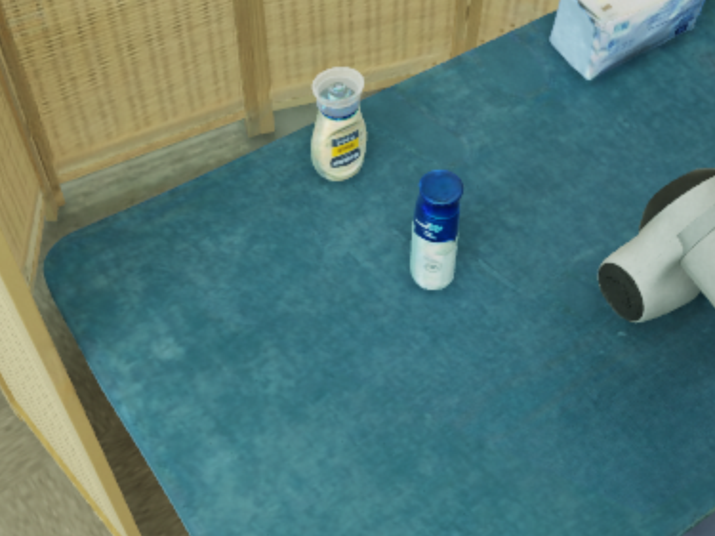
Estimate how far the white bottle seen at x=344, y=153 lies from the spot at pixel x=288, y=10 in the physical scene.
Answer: Looks like 0.94m.
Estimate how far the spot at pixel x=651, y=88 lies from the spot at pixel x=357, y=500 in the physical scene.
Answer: Looks like 0.73m.
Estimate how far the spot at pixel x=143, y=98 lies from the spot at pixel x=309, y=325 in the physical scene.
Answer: Looks like 1.11m.
